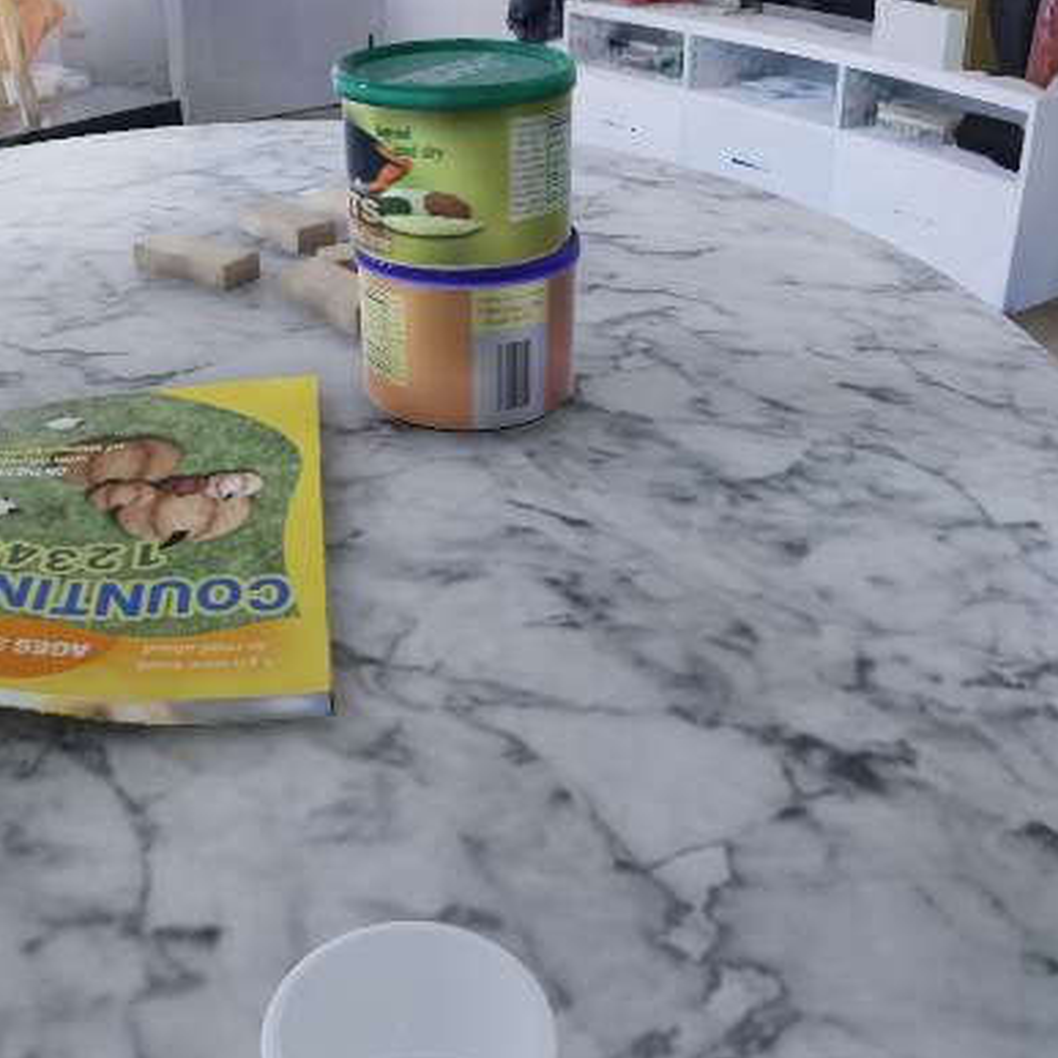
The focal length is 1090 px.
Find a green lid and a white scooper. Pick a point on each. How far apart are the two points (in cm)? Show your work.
Green lid: at (427, 64), depth: about 37.8 cm
White scooper: at (419, 1032), depth: about 14.8 cm
Difference in the image plane: about 23.8 cm
Depth difference = 37.8 - 14.8 = 23.0 cm
Straight-line distance = sqrt(difference in the image plane^2 + depth difference^2) = sqrt(23.8^2 + 23.0^2) = 33.1 cm
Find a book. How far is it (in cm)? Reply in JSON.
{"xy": [28, 572], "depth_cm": 30.3}
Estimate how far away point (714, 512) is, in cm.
36.1
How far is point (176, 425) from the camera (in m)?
0.39
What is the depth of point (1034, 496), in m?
0.37
